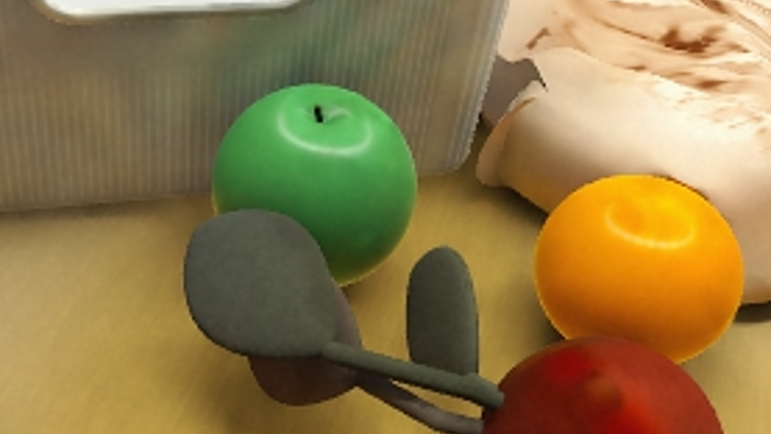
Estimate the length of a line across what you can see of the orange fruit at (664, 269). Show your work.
Actual size ≈ 7.6 cm
Edge pixels: (537, 241), (742, 287)
Apparent size = √((742 - 537)² + (287 - 241)²) = 210 px
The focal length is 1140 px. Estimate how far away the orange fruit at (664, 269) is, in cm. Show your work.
Distance = focal length · actual size / apparent size = 1140 · 7.6 / 210 = 41.3 cm
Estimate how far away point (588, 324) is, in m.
0.41
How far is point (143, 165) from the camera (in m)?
0.46
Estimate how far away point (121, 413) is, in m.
0.40
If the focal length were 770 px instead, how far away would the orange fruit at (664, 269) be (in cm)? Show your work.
Distance = focal length · actual size / apparent size = 770 · 7.6 / 210 = 27.9 cm
